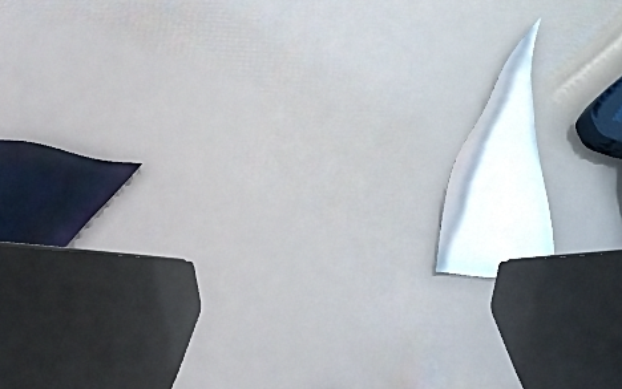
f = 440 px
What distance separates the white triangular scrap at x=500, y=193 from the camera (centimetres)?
17.9 centimetres
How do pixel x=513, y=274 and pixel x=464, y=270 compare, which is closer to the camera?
pixel x=513, y=274
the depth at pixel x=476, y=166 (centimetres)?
18.4 centimetres
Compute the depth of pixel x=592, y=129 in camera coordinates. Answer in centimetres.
17.3 centimetres
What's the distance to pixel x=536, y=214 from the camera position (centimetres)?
17.5 centimetres
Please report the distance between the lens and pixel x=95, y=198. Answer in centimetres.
19.7 centimetres
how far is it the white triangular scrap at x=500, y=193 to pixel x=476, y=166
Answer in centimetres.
1.5 centimetres
